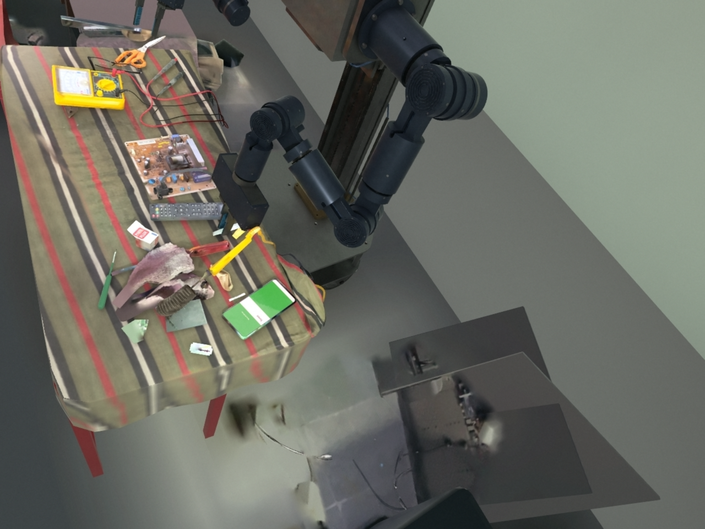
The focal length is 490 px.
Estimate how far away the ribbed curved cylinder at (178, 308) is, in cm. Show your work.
Real size ≈ 9.3 cm
Opposite edges: (159, 315), (201, 302)
Size in the image = √((201 − 159)² + (315 − 302)²) = 44 px
Distance from the camera = focal length × real size / size in the image = 490 × 9.3 / 44 = 103.6 cm
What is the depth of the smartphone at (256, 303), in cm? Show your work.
Real size ≈ 7.7 cm
Opposite edges: (249, 294), (269, 322)
Size in the image = √((269 − 249)² + (322 − 294)²) = 34 px
Distance from the camera = focal length × real size / size in the image = 490 × 7.7 / 34 = 111.0 cm
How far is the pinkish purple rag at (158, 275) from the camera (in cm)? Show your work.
Real size ≈ 18.1 cm
Opposite edges: (112, 304), (190, 256)
Size in the image = √((190 − 112)² + (304 − 256)²) = 92 px
Distance from the camera = focal length × real size / size in the image = 490 × 18.1 / 92 = 96.4 cm
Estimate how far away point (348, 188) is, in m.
1.800
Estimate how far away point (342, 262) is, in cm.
187.4
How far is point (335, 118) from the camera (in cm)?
157.6
